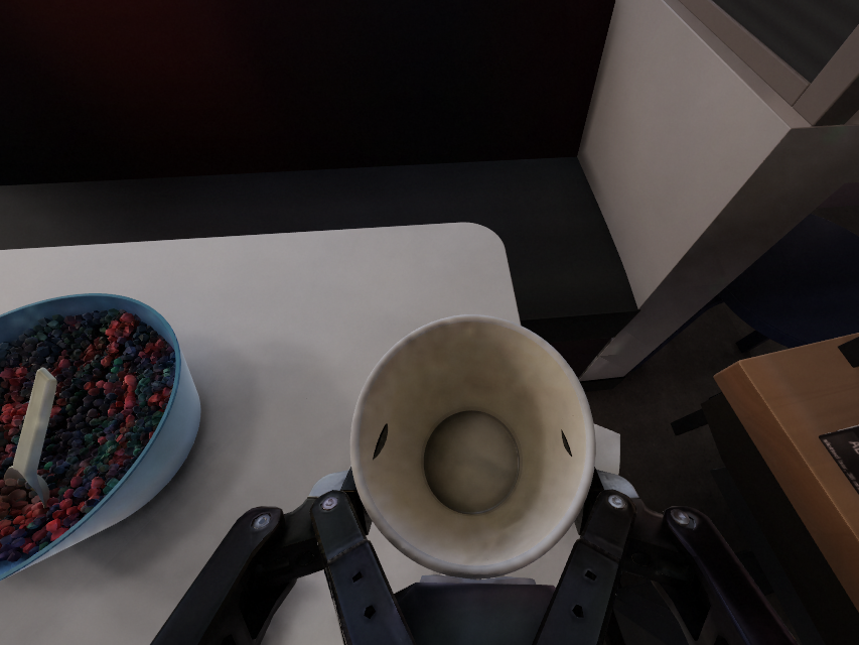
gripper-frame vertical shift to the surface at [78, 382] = 2cm down
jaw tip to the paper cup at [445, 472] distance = 7cm
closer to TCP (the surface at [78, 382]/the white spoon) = the white spoon
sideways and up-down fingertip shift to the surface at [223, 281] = 24cm to the left, then 2cm up
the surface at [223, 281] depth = 33cm
